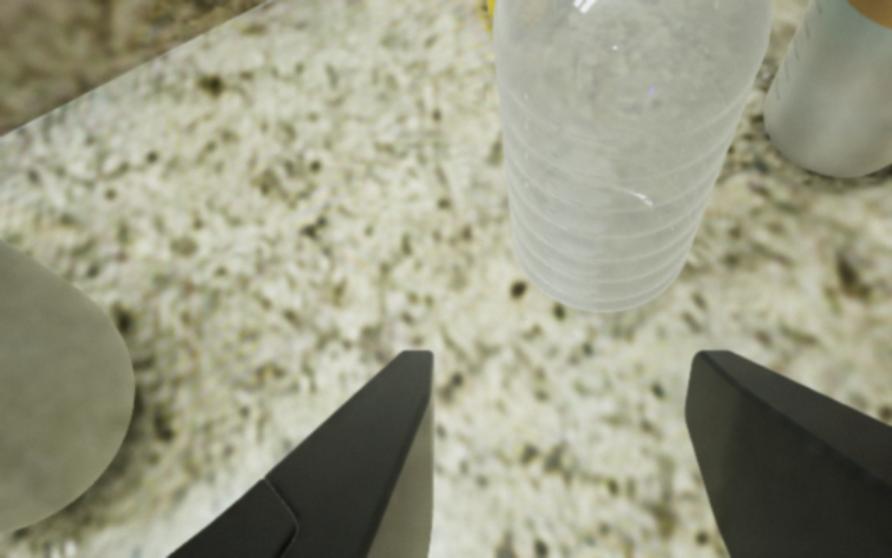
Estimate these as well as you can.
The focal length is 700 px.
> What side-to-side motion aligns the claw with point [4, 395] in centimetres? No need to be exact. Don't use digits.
Left: thirteen centimetres
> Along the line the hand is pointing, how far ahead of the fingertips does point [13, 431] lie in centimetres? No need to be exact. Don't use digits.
Eight centimetres
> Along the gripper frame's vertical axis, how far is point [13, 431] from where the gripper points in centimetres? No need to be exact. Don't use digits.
Down: six centimetres
